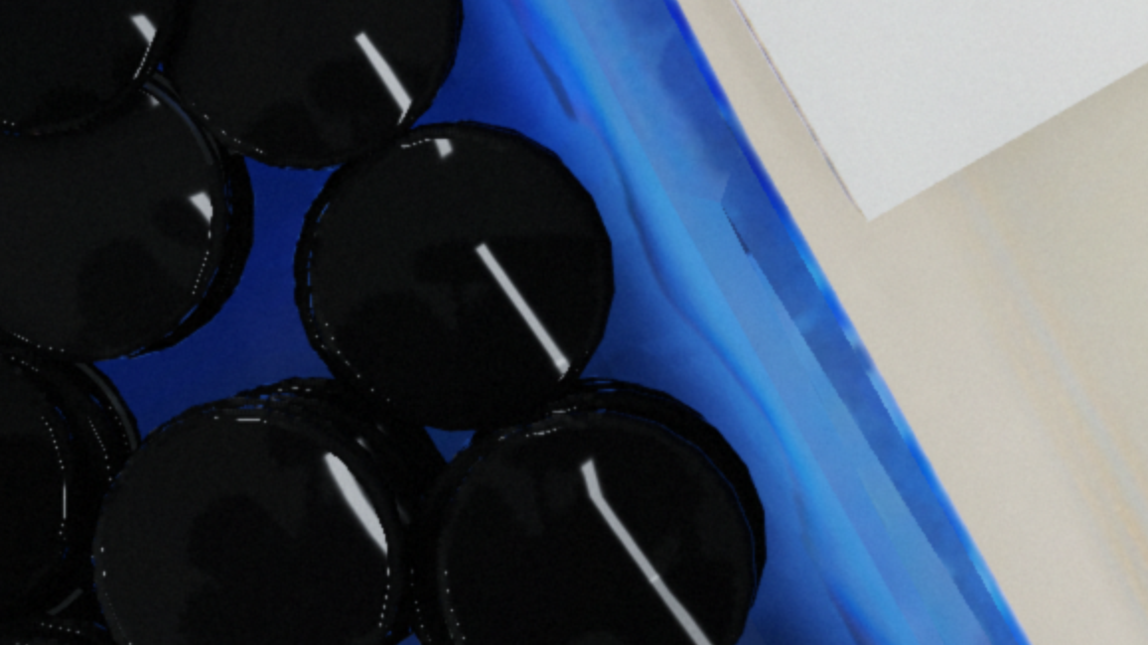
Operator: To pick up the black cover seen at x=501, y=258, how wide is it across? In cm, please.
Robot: Approx. 3.6 cm.
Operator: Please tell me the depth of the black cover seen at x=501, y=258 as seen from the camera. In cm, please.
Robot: Approx. 19.9 cm.
